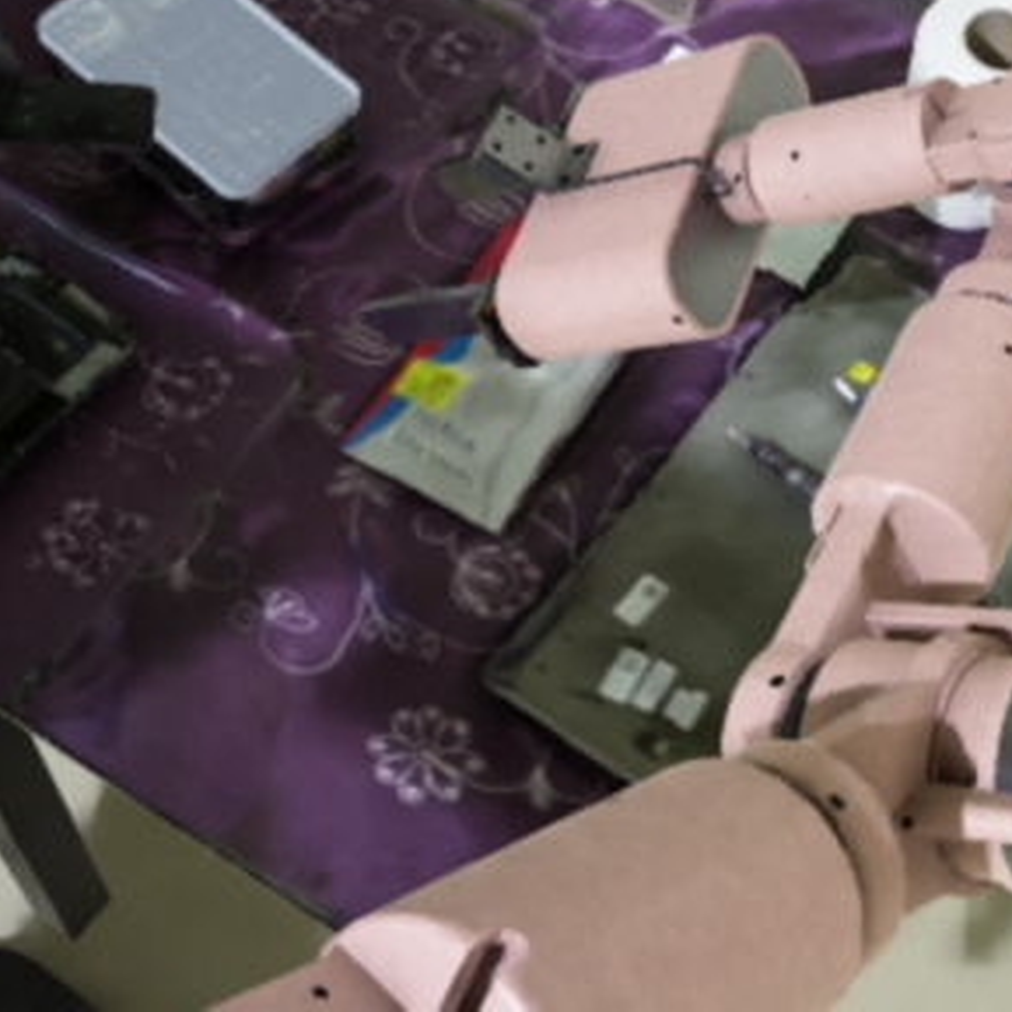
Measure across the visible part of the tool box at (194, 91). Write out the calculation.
Physical size ≈ 10.6 cm
Opposite edges: (133, 162), (266, 10)
Size in the image = sqrt((266 - 133)^2 + (162 - 10)^2) = 202 px
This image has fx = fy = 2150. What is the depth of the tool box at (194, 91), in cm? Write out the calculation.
Depth = focal length * physical size / size in the image = 2150 * 10.6 / 202 = 112.8 cm
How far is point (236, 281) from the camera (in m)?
1.107
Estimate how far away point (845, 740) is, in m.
0.577
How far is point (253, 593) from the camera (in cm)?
101.3
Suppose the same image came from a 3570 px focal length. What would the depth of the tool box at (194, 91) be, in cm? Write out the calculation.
Depth = focal length * physical size / size in the image = 3570 * 10.6 / 202 = 187.3 cm
